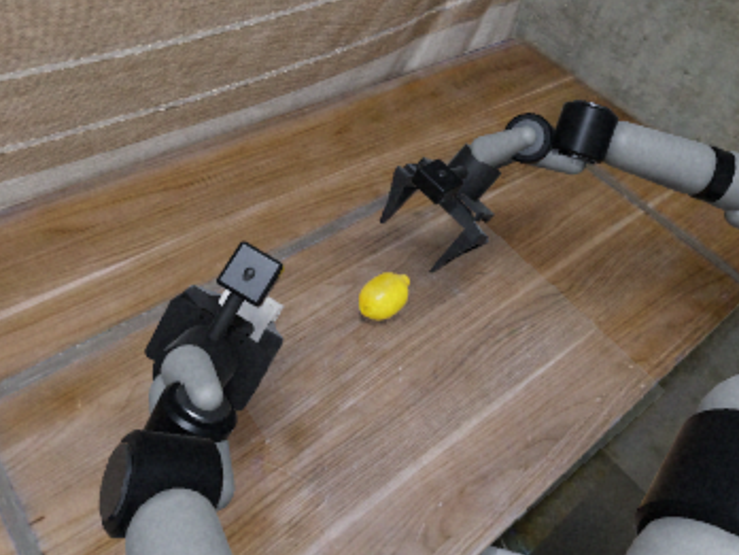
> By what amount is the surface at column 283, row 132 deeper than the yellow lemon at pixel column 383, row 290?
25.8 centimeters behind.
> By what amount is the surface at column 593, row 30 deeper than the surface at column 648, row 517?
104.3 centimeters behind.
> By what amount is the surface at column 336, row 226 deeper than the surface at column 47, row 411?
24.9 centimeters behind.
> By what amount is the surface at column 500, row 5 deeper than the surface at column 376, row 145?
19.7 centimeters behind.
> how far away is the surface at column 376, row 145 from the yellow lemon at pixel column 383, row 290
About 37.4 centimeters, straight-line.
